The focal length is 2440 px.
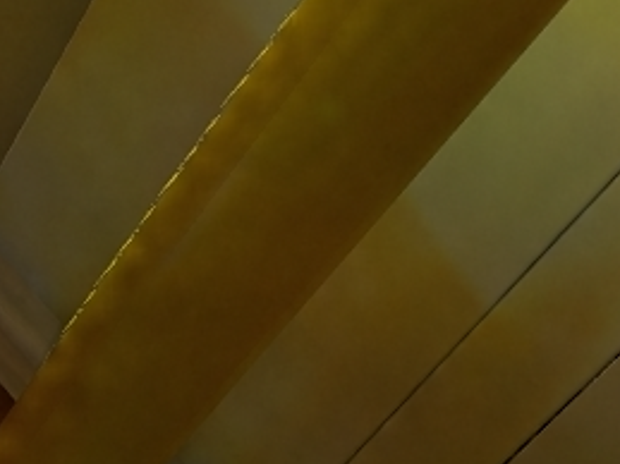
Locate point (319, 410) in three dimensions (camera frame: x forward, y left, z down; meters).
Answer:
(1.294, -0.005, 0.094)

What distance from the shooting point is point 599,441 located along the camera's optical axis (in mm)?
1141

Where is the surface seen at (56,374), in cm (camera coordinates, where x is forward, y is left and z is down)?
(92.3, 9.6, 5.4)

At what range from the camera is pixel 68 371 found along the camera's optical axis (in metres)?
0.912

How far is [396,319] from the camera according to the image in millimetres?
1217

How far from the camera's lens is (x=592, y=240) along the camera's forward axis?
1.100m

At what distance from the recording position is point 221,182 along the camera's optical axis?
79.3 centimetres

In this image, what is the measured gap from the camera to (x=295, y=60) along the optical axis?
0.743 metres

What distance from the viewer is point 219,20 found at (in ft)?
3.935

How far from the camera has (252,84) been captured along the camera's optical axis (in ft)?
2.537

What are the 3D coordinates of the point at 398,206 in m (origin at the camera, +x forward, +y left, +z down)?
(1.176, -0.043, -0.012)

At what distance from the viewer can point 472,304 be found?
3.852 feet
